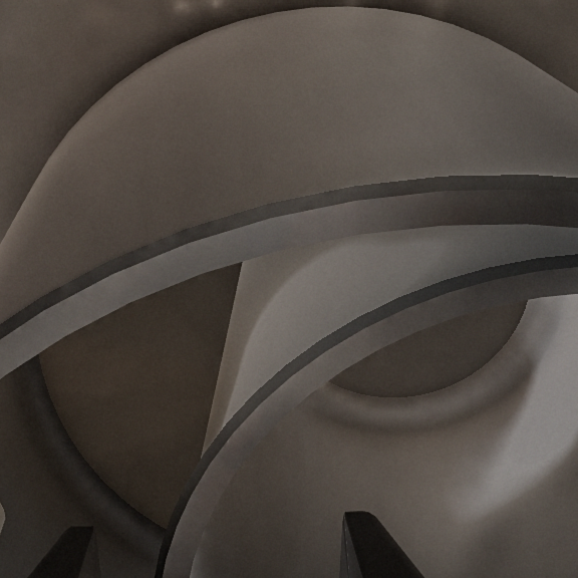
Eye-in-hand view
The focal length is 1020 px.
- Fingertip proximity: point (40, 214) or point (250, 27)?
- Point (40, 214)
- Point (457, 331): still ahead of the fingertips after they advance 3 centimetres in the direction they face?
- Yes
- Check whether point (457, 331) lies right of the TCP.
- Yes
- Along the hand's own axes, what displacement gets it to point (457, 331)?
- Right: 4.6 centimetres; down: 2.0 centimetres; forward: 8.1 centimetres
